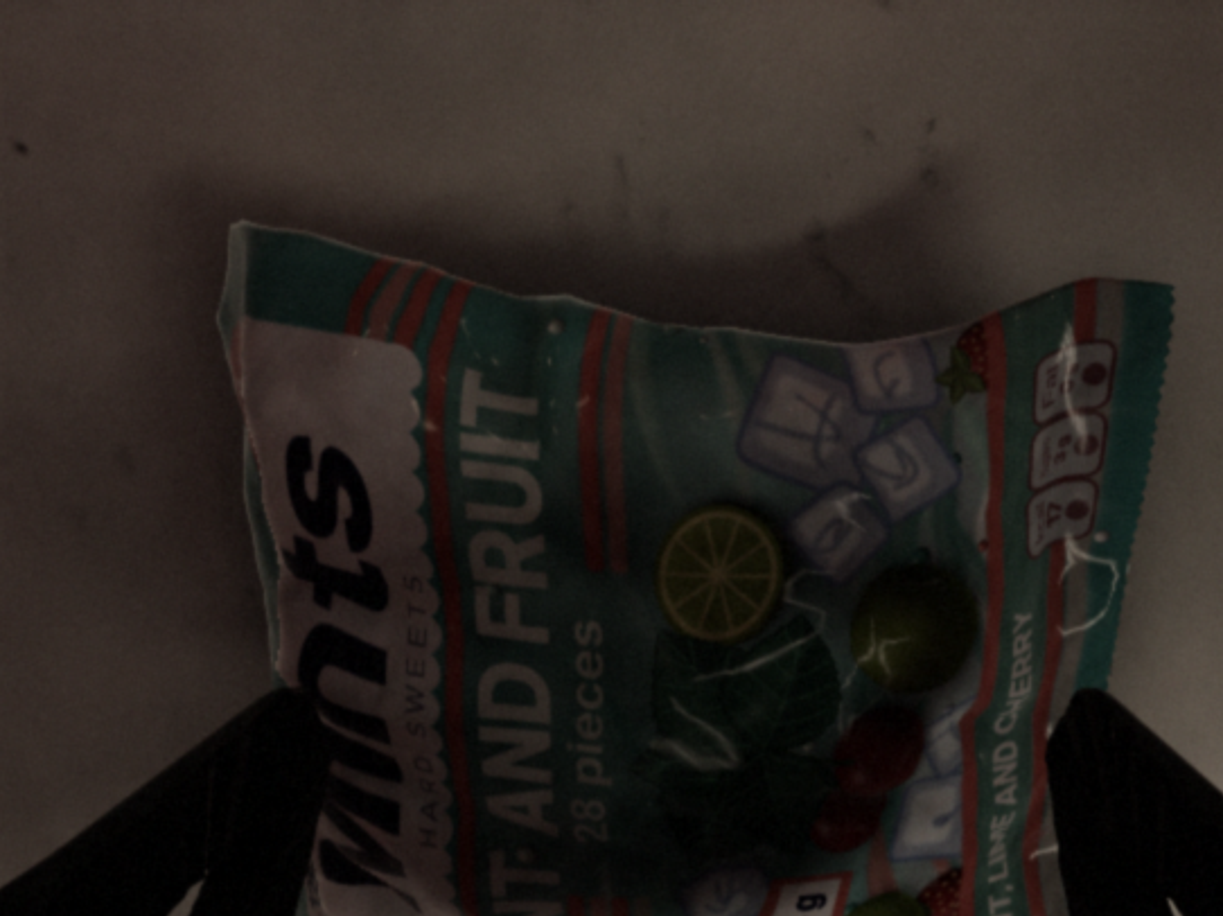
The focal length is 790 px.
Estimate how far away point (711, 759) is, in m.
0.112
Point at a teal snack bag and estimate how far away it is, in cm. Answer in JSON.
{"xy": [849, 556], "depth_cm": 11.0}
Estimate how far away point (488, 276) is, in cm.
14.7
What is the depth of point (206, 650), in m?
0.151
